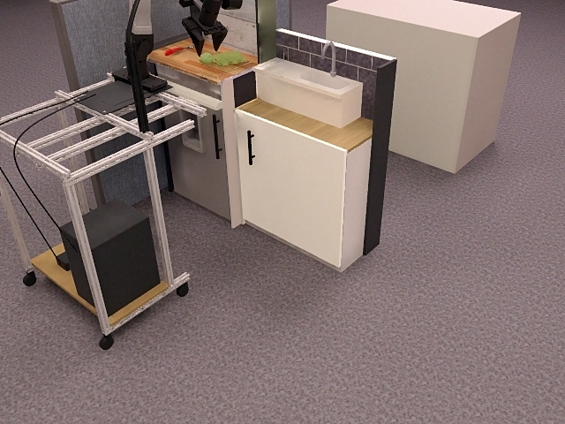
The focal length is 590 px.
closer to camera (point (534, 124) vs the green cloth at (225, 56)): The green cloth at (225, 56)
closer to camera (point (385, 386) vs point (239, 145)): Point (385, 386)
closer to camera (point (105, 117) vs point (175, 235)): Point (105, 117)
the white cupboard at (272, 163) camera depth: 2.01 metres
